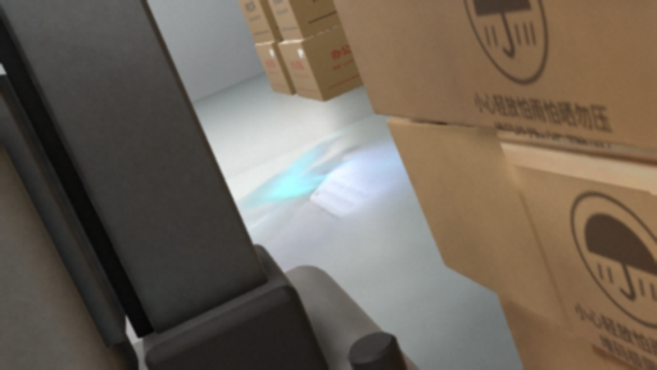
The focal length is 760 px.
range to pixel (60, 284):
54.7cm.
sensor-to-pixel (519, 211) distance:
45.8cm.
pixel (356, 125) to pixel (60, 284) dist:
211.3cm.
excess range of pixel (271, 302) relative to pixel (596, 307):
16.5cm.
camera-to-pixel (481, 347) distance:
96.0cm.
d(pixel (519, 211), pixel (481, 347)):
54.2cm.
pixel (356, 125) or pixel (451, 278) farther away:
Pixel (356, 125).
pixel (451, 278) / pixel (271, 302) distance:
64.4cm.
